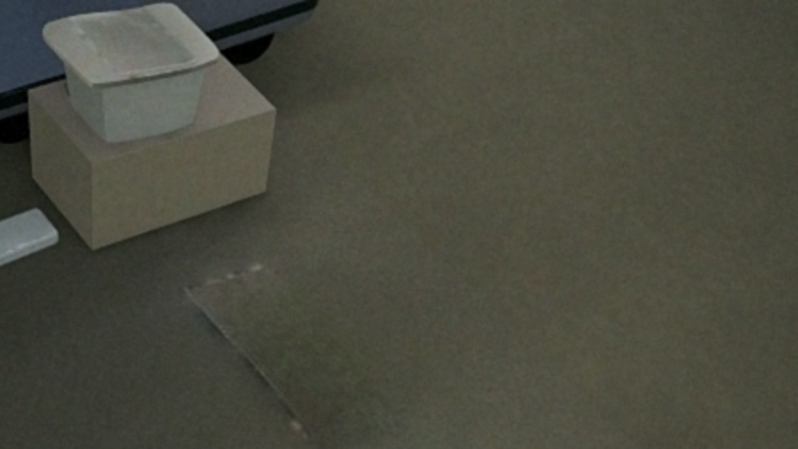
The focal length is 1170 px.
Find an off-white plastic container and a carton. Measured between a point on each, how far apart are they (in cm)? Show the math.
Off-white plastic container: at (87, 39), depth ≈ 173.3 cm
Carton: at (105, 190), depth ≈ 181.0 cm
Gap across the image ≈ 22.0 cm
Depth gap = 181.0 - 173.3 = 7.7 cm
Total distance = √(gap across the image² + depth gap²) = √(22.0² + 7.7²) = 23.3 cm
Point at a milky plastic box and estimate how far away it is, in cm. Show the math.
Location: (160, 100)
Edge pixels: (71, 102), (196, 107)
Size in the image = √((196 - 71)² + (107 - 102)²) = 125 px
Real size ≈ 19.0 cm
Depth = focal length · real size / size in the image = 1170 · 19.0 / 125 = 177.8 cm
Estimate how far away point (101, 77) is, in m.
1.679
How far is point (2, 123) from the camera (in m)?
1.970
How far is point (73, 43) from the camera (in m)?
1.721
